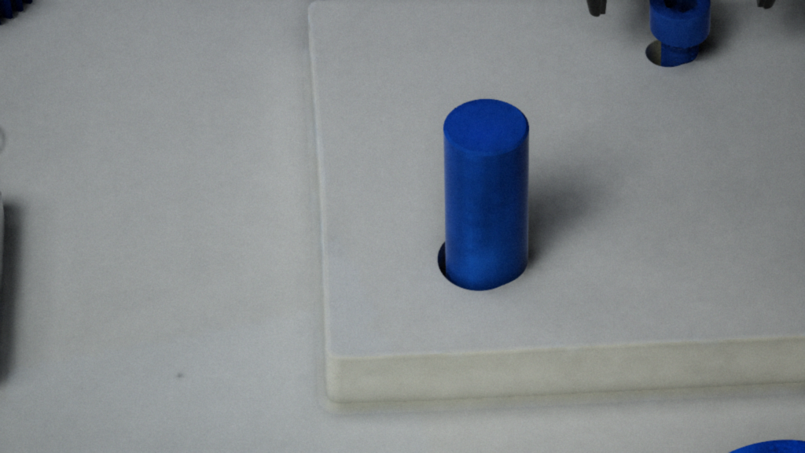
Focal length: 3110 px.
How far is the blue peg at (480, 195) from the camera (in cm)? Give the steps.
Actual size ≈ 1.6 cm
Endpoints: (444, 195), (528, 195)
Apparent size = 528 − 444 = 84 px
Distance from the camera = focal length × actual size / apparent size = 3110 × 1.6 / 84 = 59.2 cm
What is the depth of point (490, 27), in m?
0.654
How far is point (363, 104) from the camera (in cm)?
63.7
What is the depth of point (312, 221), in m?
0.632
